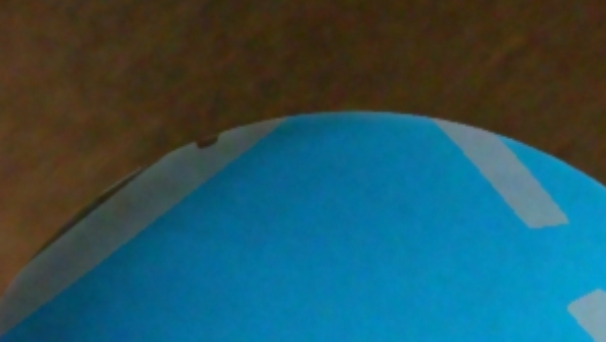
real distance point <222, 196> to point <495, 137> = 2.0cm
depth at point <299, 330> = 6.6cm
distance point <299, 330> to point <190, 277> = 0.8cm
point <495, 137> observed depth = 8.4cm
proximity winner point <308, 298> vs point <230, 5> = Point <308, 298>
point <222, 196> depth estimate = 7.5cm
